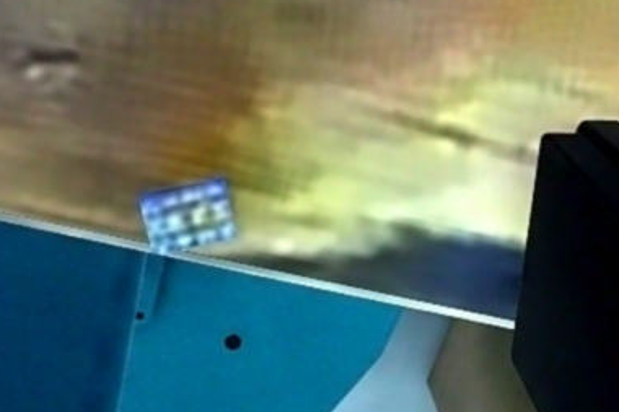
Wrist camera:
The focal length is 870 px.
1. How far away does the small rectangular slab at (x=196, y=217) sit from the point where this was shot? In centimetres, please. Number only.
10.0
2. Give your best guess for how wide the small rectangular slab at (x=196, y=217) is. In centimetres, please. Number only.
1.0
